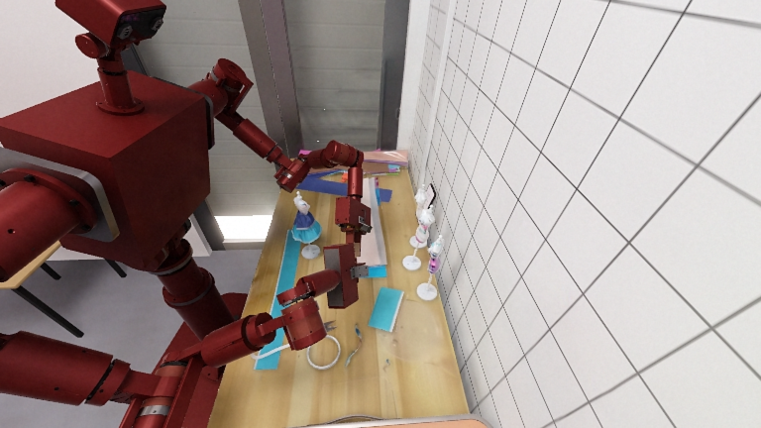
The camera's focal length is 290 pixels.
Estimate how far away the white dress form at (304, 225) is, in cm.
94.2
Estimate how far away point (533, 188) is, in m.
0.491
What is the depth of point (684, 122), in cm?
26.6
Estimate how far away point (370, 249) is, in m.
1.025
